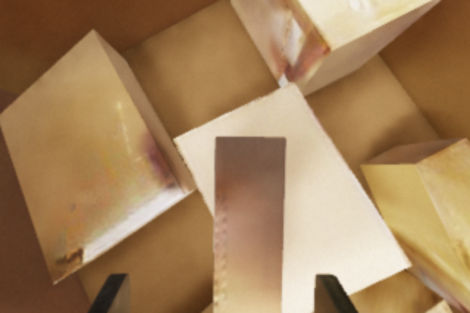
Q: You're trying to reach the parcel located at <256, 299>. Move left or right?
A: Right.
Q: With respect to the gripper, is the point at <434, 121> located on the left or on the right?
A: Right.
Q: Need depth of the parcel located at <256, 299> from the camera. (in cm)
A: 18 centimetres.
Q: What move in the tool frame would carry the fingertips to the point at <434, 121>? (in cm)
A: 32 centimetres right, 4 centimetres up, 30 centimetres forward.
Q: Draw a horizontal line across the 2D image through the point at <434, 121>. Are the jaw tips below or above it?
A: Below.
